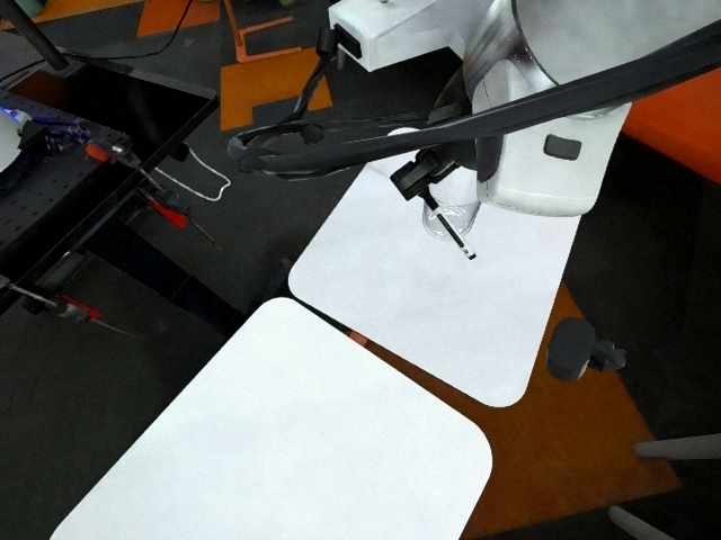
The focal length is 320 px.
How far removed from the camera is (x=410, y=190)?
27.0 centimetres

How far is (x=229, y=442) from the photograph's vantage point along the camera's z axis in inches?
15.16

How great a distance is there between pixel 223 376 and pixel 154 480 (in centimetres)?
13.2

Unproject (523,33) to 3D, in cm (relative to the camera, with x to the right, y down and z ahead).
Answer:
(7.5, -10.9, 14.5)

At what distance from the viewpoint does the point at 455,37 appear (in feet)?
0.635

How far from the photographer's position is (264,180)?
1.464 meters

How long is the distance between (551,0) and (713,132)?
3.395 feet

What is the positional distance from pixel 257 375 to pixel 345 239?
0.237m

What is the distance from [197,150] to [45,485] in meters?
1.423

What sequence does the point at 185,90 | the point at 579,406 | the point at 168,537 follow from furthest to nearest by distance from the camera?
the point at 579,406 → the point at 185,90 → the point at 168,537

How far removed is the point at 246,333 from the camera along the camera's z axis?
449 mm

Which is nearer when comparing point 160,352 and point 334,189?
point 160,352

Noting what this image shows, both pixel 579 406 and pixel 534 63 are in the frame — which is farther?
pixel 579 406

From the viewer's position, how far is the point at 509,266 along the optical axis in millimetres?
460

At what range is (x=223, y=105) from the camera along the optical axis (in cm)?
176.7

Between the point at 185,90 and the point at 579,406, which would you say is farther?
the point at 579,406

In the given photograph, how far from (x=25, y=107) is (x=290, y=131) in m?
0.698

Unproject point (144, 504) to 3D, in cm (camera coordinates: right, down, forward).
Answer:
(-24.7, 26.9, 36.3)

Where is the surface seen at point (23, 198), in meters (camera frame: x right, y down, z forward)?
(-0.467, -0.099, 0.438)

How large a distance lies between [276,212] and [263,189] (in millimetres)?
157

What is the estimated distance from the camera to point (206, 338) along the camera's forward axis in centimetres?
112.4

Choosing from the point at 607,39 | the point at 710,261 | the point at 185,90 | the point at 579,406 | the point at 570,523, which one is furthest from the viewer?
the point at 710,261

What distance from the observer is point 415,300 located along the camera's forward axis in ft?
1.471
